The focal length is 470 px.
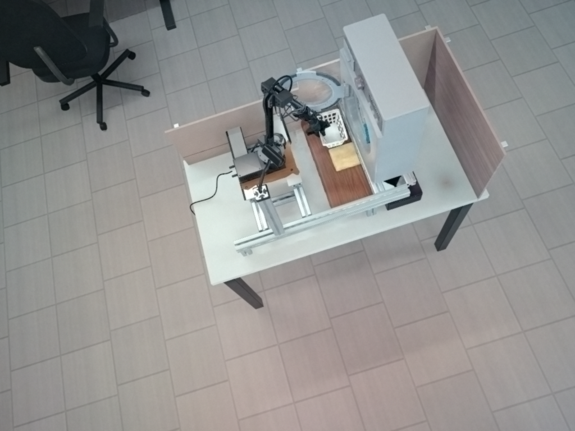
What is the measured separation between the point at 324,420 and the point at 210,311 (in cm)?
83.7

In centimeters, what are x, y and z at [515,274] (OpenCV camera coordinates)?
(120.5, 31.1, 247.7)

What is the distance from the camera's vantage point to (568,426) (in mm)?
2199

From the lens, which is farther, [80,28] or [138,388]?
[80,28]

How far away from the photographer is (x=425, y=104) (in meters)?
1.381

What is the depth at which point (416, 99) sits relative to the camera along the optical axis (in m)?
1.390

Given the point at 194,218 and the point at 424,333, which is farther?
the point at 194,218

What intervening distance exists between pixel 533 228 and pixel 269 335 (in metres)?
1.549

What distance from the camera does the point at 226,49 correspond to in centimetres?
329.0

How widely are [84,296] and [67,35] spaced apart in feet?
4.798

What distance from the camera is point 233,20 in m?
3.374

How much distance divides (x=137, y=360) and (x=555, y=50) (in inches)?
122.85

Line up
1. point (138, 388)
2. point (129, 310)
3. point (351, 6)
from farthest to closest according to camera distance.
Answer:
point (351, 6) → point (129, 310) → point (138, 388)

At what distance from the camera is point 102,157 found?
3.110 m

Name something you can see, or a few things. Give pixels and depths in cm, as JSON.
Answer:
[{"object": "yellow folded cloth", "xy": [348, 157], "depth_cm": 188.4}, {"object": "washing machine", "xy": [382, 109], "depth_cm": 139.5}, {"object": "white basket", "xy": [335, 138], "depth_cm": 189.8}]

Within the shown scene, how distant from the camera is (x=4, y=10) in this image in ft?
7.301

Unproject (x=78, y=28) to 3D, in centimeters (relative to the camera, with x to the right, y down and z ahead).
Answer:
(-129.0, -115.5, 289.5)

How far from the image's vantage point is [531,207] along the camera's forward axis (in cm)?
259.1
